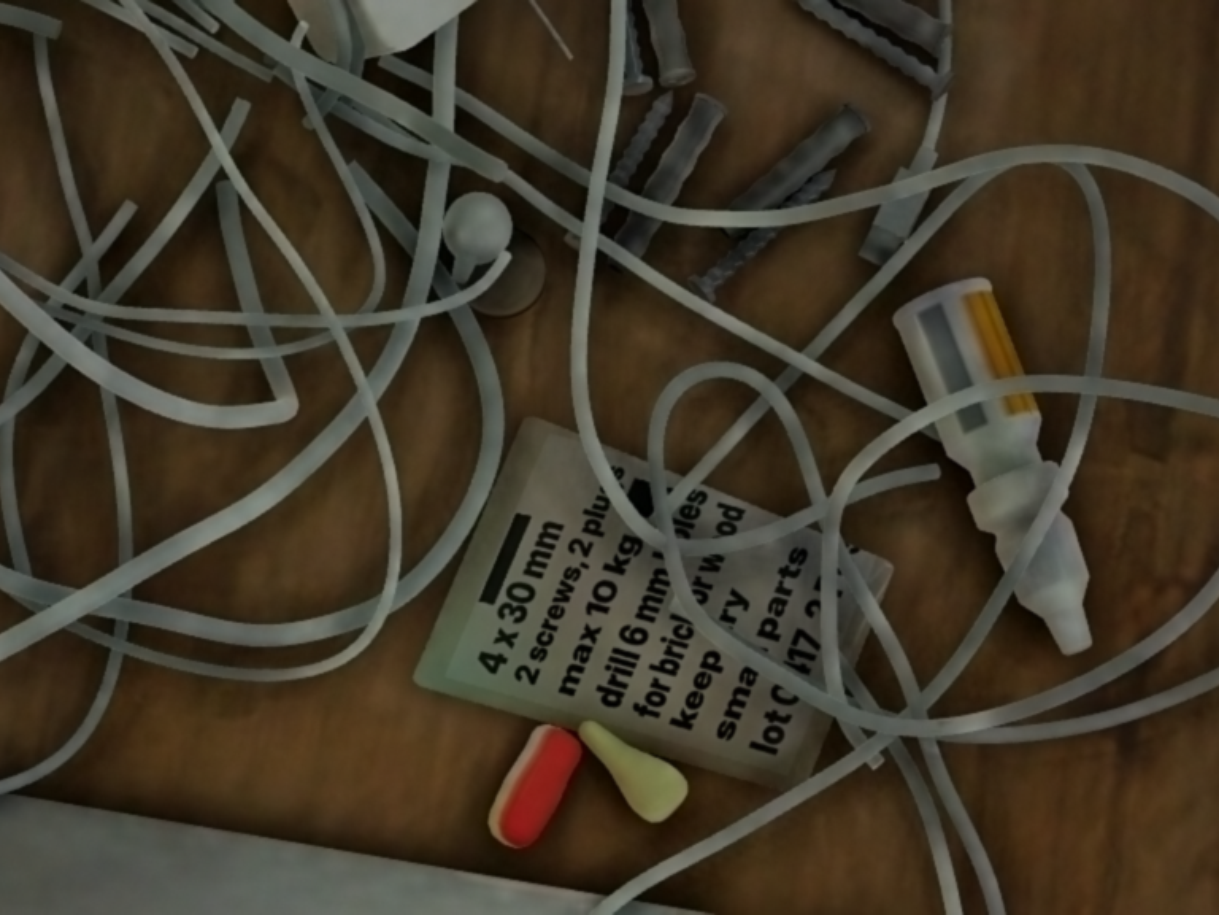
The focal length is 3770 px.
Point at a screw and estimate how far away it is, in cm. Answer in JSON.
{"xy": [748, 248], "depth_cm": 76.6}
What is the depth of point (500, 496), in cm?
76.0
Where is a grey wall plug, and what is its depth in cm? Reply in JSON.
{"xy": [918, 24], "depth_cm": 77.4}
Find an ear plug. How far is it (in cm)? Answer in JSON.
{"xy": [548, 779], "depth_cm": 73.7}
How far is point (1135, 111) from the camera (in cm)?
77.4
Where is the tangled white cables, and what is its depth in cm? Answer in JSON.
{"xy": [470, 224], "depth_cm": 75.7}
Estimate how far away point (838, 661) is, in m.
0.74
